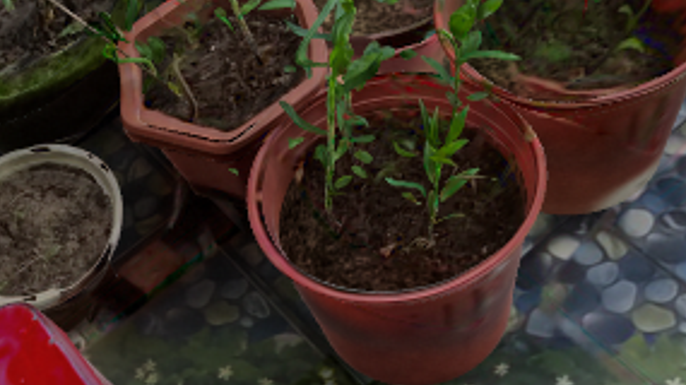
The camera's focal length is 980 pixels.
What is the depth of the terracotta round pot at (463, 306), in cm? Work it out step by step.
Real span: about 33.0 cm
Opposite edges: (284, 124), (546, 190)
Apparent span = sqrt((546 - 284)^2 + (190 - 124)^2) = 270 px
Depth = focal length * real span / apparent span = 980 * 33.0 / 270 = 119.8 cm
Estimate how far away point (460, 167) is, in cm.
119.0
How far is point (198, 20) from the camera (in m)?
1.35
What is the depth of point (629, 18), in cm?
120.2
